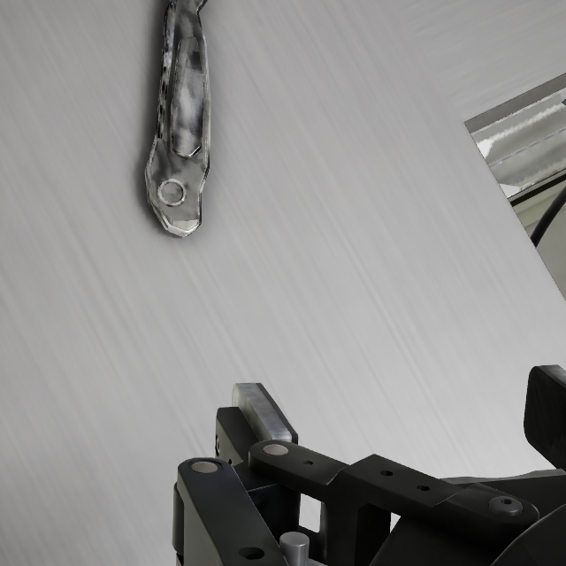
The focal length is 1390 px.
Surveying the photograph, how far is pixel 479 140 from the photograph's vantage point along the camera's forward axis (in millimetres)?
907

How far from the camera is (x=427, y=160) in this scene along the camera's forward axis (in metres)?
0.58

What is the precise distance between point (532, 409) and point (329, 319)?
19.7 centimetres

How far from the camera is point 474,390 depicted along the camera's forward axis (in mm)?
563

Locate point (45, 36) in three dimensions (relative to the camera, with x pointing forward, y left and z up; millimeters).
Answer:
(553, 94, 98)

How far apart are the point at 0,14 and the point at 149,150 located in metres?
0.08

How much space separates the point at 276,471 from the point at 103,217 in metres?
0.26

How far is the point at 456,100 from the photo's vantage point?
596mm

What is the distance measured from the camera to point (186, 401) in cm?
52.9

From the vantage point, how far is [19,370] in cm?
51.5

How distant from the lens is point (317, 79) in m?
0.58

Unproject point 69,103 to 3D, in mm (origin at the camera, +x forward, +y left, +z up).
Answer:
(548, 84, 71)

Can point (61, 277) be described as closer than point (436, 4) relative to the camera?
Yes

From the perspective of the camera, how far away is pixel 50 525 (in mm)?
504

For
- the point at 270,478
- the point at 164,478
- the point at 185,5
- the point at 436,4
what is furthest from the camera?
the point at 436,4

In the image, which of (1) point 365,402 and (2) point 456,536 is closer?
(2) point 456,536

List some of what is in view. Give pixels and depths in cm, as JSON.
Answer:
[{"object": "black power cable", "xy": [549, 216], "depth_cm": 100.6}]

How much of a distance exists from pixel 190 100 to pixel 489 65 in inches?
5.51
